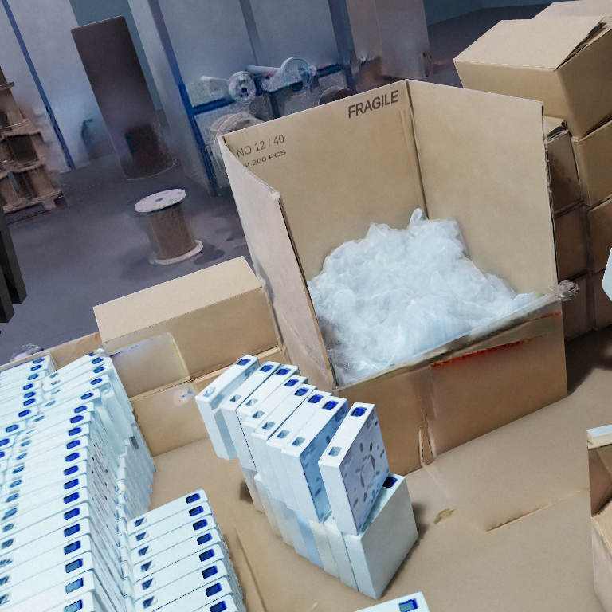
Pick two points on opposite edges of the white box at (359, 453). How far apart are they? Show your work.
Physical size ≈ 9.6 cm
Opposite edges: (332, 511), (377, 418)
Apparent size = √((377 - 332)² + (511 - 418)²) = 103 px
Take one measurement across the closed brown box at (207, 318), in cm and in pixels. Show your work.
Physical size ≈ 21.6 cm
Opposite edges: (106, 354), (265, 298)
Apparent size = √((265 - 106)² + (354 - 298)²) = 169 px
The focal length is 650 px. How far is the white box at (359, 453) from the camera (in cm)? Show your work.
Distance = focal length · physical size / apparent size = 650 · 9.6 / 103 = 60.6 cm
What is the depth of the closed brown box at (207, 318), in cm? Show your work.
Distance = focal length · physical size / apparent size = 650 · 21.6 / 169 = 83.1 cm
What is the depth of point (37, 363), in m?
0.86
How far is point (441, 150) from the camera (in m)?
0.89
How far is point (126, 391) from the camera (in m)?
0.87
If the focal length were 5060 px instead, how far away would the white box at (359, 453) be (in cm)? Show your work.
Distance = focal length · physical size / apparent size = 5060 · 9.6 / 103 = 471.6 cm
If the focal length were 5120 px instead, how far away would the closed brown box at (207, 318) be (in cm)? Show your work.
Distance = focal length · physical size / apparent size = 5120 · 21.6 / 169 = 654.4 cm
